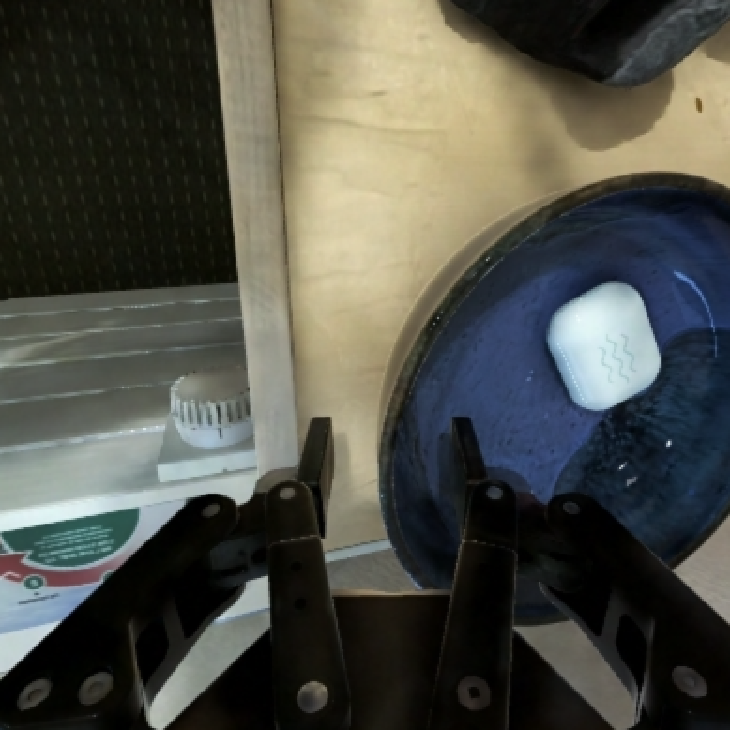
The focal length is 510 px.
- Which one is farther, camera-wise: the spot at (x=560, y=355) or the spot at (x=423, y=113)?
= spot at (x=560, y=355)
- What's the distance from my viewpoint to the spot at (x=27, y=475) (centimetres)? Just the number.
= 34.0
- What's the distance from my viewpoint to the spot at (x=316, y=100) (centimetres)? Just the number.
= 17.9
